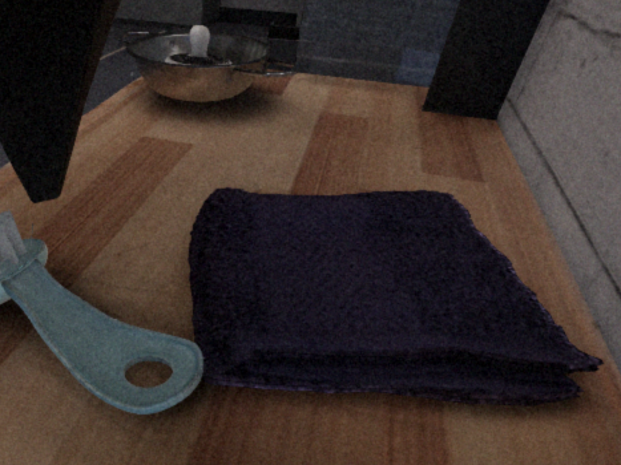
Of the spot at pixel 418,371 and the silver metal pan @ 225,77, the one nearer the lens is the spot at pixel 418,371.
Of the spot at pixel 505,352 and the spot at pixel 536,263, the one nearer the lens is the spot at pixel 505,352.
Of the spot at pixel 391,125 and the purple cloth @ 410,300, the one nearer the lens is the purple cloth @ 410,300.
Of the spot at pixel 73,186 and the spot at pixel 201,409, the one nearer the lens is the spot at pixel 201,409.
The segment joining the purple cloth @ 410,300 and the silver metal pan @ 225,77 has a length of 20.3 cm.
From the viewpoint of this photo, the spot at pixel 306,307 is 14.9 cm away.
